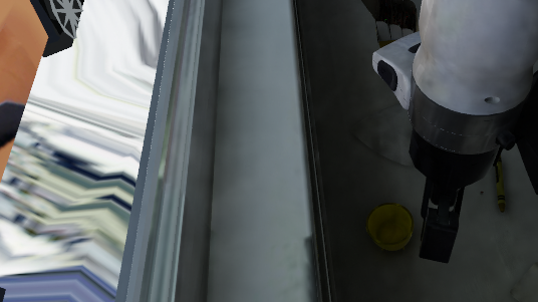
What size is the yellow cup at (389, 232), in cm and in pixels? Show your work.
True span ≈ 6.1 cm
Edges: (389, 202), (389, 250)
Apparent span = 250 - 202 = 48 px
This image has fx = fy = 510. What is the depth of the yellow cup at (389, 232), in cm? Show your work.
Depth = focal length · true span / apparent span = 510 · 6.1 / 48 = 64.8 cm
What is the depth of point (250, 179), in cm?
42.3
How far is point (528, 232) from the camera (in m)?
0.626
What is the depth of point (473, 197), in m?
0.674
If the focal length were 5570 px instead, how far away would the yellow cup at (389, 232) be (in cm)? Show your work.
Depth = focal length · true span / apparent span = 5570 · 6.1 / 48 = 707.9 cm
